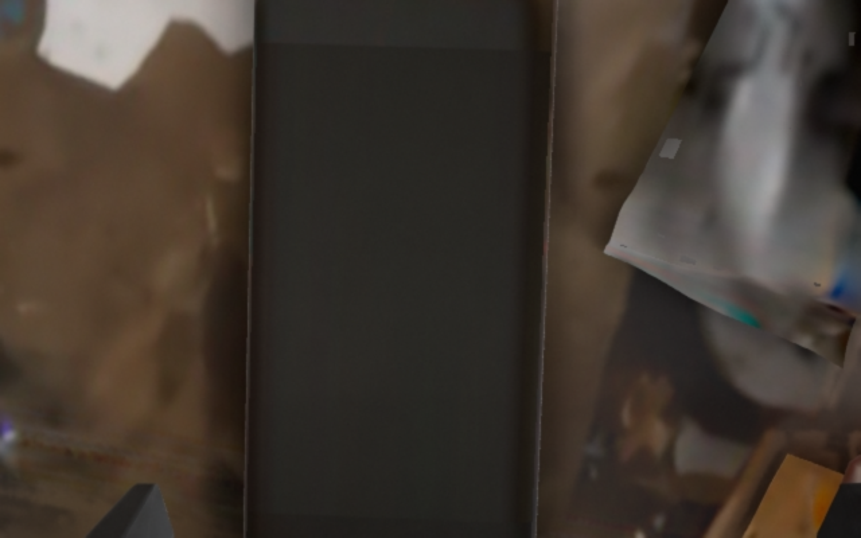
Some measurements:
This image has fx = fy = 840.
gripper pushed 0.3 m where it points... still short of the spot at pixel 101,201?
no
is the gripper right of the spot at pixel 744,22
no
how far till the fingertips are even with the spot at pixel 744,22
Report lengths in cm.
roughly 13.0 cm
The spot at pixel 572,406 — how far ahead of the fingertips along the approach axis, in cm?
roughly 9.0 cm
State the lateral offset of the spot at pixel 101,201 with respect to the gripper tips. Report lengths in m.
left 0.102 m
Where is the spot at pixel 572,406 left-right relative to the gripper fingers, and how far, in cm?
right 3.1 cm
